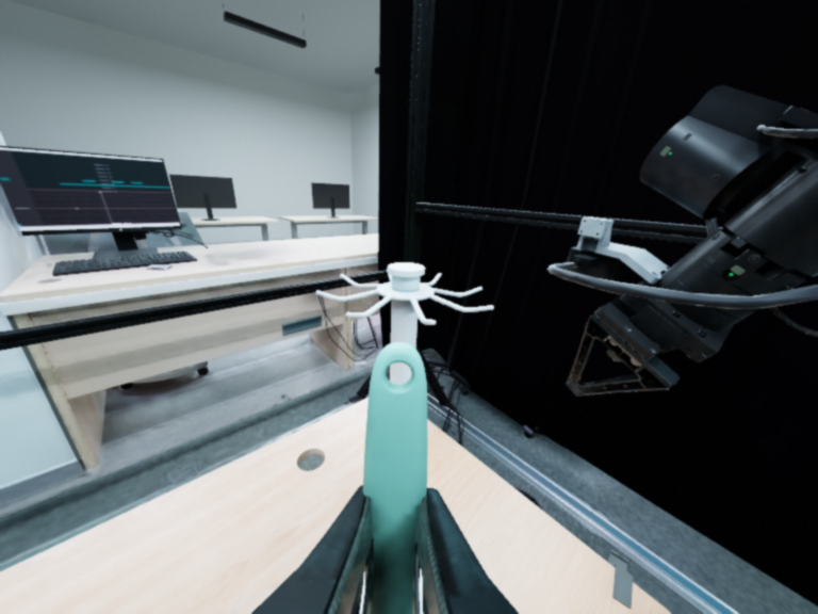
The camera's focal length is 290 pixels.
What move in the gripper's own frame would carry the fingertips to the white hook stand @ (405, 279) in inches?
0.1 inches right; 2.1 inches up; 4.6 inches forward
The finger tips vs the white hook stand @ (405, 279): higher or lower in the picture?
lower
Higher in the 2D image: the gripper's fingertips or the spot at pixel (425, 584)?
the gripper's fingertips
